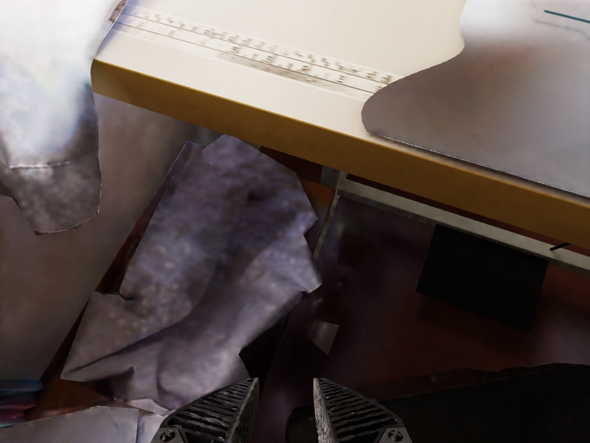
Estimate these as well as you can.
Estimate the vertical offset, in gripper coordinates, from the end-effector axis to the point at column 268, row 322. Move the gripper 0.073 m down.
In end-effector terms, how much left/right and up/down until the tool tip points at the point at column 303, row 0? 0.011 m right and 0.249 m up.
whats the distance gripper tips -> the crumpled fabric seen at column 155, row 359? Approximately 0.345 m.
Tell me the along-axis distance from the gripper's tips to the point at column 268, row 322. It's 0.301 m.
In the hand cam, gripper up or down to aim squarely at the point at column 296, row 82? Camera frame says up.
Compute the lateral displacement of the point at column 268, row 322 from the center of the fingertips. It comes to 0.034 m left.
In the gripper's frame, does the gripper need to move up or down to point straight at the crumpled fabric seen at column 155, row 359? Move down.
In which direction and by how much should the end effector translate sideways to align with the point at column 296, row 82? About 0.005 m right.
